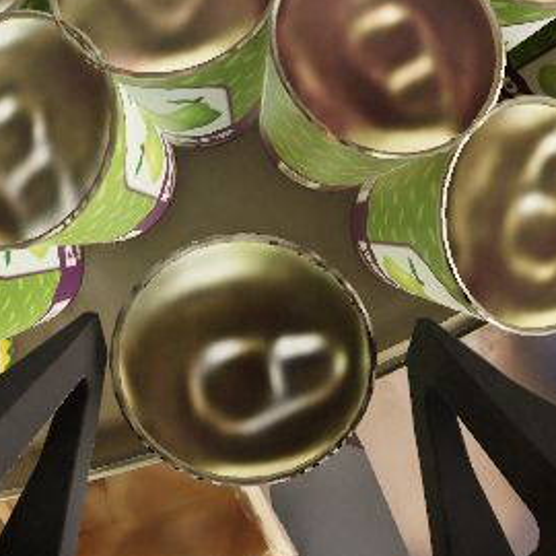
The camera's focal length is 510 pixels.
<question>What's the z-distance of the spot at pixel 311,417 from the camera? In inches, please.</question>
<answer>Around 4.3 in.</answer>
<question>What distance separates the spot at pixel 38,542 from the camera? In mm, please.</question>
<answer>I'd say 84 mm.</answer>
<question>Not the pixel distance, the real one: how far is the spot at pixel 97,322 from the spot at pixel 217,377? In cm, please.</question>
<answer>Just about 2.9 cm.</answer>
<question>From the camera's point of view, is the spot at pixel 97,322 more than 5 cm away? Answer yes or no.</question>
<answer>yes</answer>
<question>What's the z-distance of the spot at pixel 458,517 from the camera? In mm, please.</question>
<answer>Estimated at 91 mm.</answer>
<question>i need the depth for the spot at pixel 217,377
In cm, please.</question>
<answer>About 10.7 cm from the camera.</answer>
